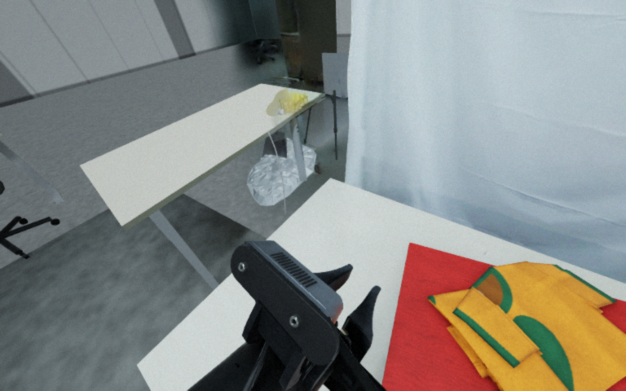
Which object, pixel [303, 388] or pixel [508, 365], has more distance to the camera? pixel [508, 365]
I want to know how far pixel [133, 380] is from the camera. 1.091 meters
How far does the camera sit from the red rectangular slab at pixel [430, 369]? 0.370 meters
